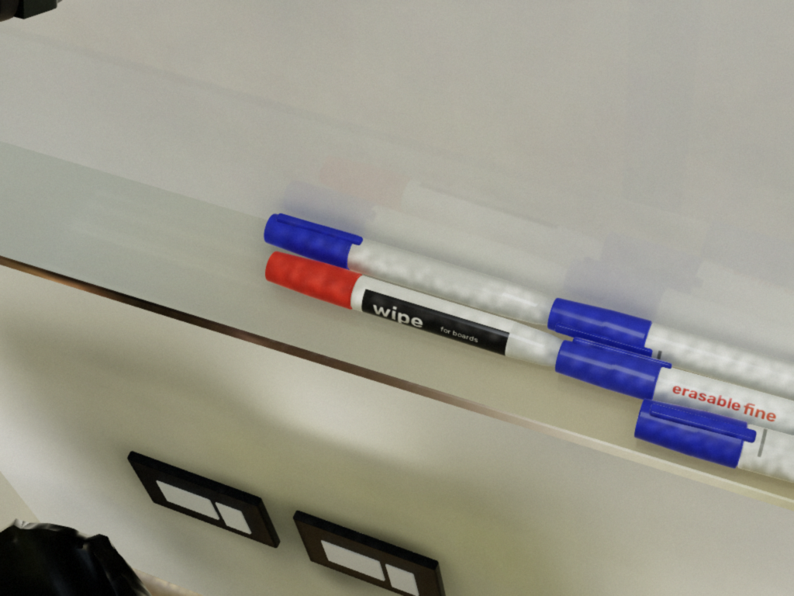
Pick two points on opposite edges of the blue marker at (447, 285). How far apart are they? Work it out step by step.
True size ~ 1.6 cm
Endpoints: (444, 298), (454, 265)
Size in pixels = sqrt((454 - 444)**2 + (298 - 265)**2) = 34 px
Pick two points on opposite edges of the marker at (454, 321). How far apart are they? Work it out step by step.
True size ~ 1.6 cm
Endpoints: (449, 339), (460, 305)
Size in pixels = sqrt((460 - 449)**2 + (339 - 305)**2) = 36 px
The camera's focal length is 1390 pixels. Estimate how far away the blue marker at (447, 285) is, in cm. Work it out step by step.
Depth = focal length * true size / size in pixels = 1390 * 1.6 / 34 = 65.4 cm
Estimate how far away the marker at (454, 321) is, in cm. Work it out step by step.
Depth = focal length * true size / size in pixels = 1390 * 1.6 / 36 = 61.8 cm
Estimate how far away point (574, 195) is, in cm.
55.2
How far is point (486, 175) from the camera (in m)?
0.565
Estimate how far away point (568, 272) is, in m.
0.599
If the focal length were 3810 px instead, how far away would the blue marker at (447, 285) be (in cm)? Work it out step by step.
Depth = focal length * true size / size in pixels = 3810 * 1.6 / 34 = 179.3 cm
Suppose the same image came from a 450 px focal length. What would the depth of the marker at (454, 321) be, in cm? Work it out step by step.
Depth = focal length * true size / size in pixels = 450 * 1.6 / 36 = 20.0 cm
